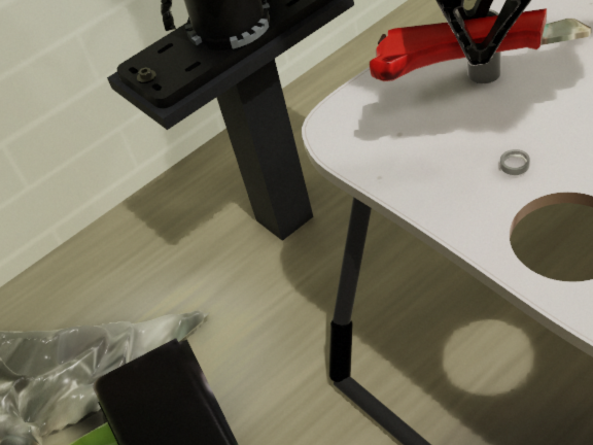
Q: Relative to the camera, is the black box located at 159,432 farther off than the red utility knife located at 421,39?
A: Yes.
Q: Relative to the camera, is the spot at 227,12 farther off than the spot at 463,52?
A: Yes.
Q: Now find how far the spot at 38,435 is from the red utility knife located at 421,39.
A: 495 mm.
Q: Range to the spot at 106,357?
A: 839 mm.
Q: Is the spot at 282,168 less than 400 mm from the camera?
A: No.
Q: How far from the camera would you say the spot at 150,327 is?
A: 860 mm.
